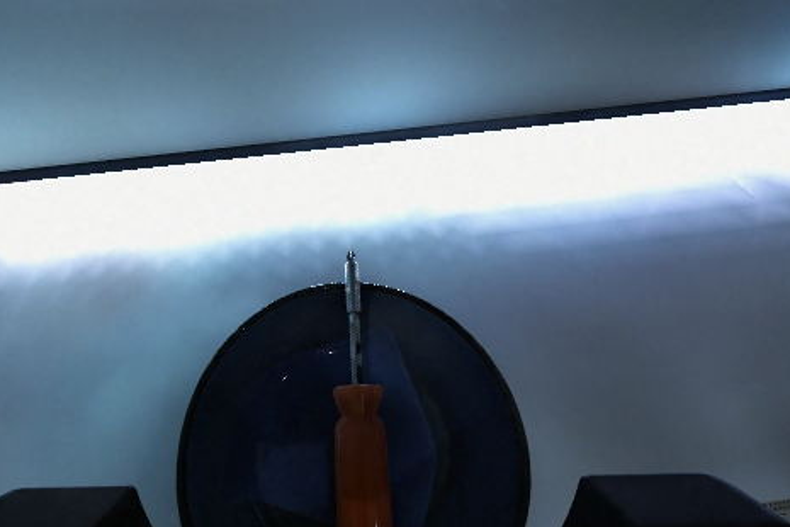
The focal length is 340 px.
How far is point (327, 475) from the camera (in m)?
0.221
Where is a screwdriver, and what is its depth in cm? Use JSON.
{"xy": [366, 502], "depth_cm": 17.6}
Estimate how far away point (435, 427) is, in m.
0.226
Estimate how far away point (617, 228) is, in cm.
34.0
